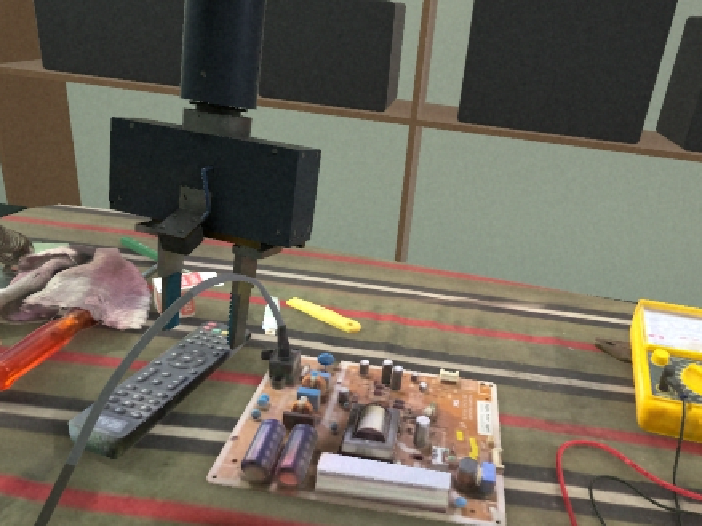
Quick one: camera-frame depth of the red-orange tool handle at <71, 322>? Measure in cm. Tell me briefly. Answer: About 52.0 cm from the camera.
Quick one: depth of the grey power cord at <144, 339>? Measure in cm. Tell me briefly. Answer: About 37.5 cm from the camera.
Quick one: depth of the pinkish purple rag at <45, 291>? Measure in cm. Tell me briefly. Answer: About 55.8 cm from the camera.
